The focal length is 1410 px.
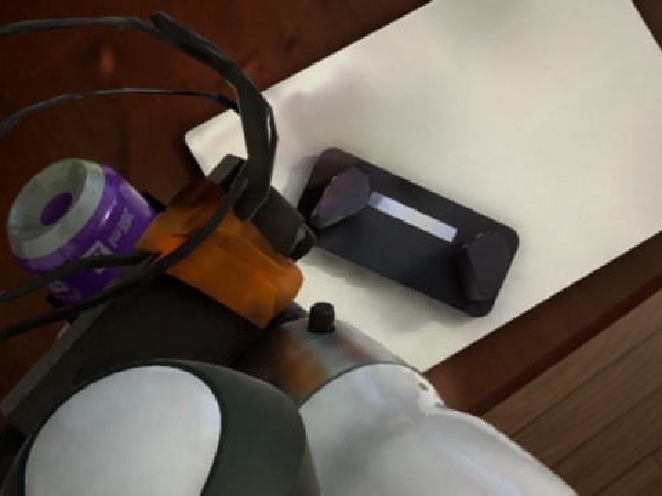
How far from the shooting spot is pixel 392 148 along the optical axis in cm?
87.7

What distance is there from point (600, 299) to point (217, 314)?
41.3cm

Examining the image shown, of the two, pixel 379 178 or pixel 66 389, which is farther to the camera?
pixel 379 178

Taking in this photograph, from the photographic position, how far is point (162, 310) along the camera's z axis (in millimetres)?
535

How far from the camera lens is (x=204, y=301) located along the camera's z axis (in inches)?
21.29

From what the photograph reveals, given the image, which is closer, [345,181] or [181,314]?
[181,314]

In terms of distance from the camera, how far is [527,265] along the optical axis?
0.882 metres

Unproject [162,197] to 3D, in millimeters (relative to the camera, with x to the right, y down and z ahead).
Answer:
(-103, -31, 859)

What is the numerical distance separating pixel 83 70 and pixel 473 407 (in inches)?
12.50

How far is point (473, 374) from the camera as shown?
0.877m

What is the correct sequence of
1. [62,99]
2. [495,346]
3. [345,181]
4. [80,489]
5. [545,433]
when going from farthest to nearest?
[545,433]
[495,346]
[345,181]
[62,99]
[80,489]

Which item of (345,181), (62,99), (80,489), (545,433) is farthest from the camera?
(545,433)

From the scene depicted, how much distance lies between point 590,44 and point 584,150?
70 millimetres

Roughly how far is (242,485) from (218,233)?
0.148 m

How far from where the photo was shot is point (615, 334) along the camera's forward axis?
1689 millimetres

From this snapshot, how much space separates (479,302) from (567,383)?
0.845 meters

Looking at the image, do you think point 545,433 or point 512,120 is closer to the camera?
point 512,120

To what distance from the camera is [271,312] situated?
0.555 m

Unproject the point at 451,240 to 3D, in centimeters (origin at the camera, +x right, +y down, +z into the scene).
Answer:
(7.4, -0.5, 86.1)

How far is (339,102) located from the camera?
2.870 feet

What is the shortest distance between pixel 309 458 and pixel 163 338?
0.128 m

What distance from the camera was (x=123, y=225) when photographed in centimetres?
67.3

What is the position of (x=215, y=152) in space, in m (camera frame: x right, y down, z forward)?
(-0.070, -0.058, 0.859)
